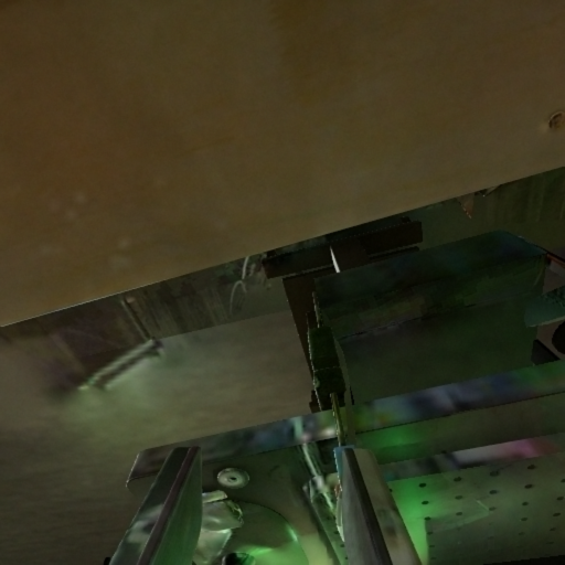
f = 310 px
[request] I want to know how far the washer at <232, 472> is from the camera. Round it.
[reply] Approximately 24 cm
[request] Which one is more in the foreground, the spot at pixel <369, 230> or the spot at pixel <100, 350>?
[reply] The spot at pixel <369, 230>
[request] What's the spatial distance between the washer at <232, 472> and the spot at pixel <161, 295>? Round it.
[reply] Approximately 106 cm
[request] Please report the distance between the lens and the spot at pixel <458, 220>. Round it.
[reply] Approximately 107 cm
[request] Estimate the distance between the camera and the spot at pixel <413, 215>. Round it.
[reply] Approximately 106 cm
[request] Straight-line distance, the spot at pixel <369, 230> to the spot at pixel <100, 350>? Round it.
[reply] Approximately 121 cm
